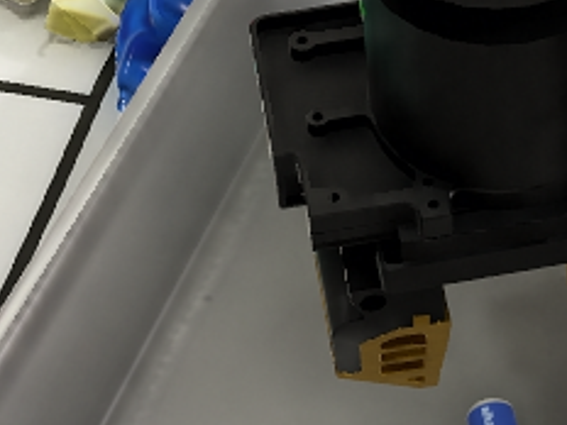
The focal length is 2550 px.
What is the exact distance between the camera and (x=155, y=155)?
0.713m

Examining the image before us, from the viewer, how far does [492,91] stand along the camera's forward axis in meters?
0.507

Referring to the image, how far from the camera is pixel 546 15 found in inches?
19.70

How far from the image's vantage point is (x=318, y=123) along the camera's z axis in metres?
0.547

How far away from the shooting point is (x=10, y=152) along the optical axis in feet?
2.492

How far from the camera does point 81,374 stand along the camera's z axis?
682mm

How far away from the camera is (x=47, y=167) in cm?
75.5

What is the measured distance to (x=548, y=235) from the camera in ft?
1.766

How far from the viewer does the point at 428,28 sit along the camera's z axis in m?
0.501
